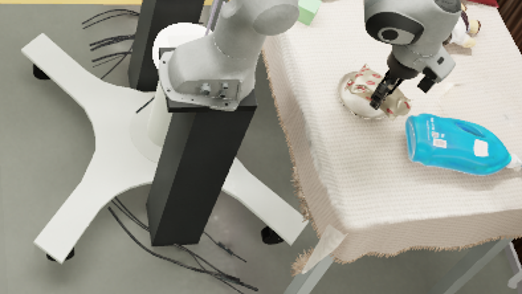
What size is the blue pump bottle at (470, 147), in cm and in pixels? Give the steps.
True size ≈ 23.5 cm
Edge pixels: (405, 135), (511, 155)
Apparent size = √((511 - 405)² + (155 - 135)²) = 108 px
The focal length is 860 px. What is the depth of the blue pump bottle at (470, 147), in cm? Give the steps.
Distance from the camera = focal length · true size / apparent size = 860 · 23.5 / 108 = 187.1 cm
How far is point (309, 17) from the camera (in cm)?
211.7
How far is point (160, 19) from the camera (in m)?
2.464
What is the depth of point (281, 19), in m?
1.636
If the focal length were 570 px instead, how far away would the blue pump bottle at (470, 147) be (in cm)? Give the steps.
Distance from the camera = focal length · true size / apparent size = 570 · 23.5 / 108 = 124.0 cm
